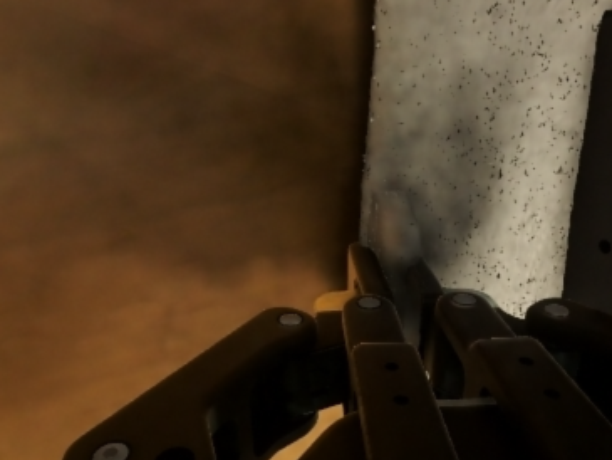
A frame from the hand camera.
point [448, 29] observed depth: 13.9 centimeters
farther one between point [453, 185] and point [72, 39]: point [453, 185]
far object point [205, 454] vs point [440, 296]: point [440, 296]
distance from point [591, 71] to point [440, 296]: 8.5 centimeters
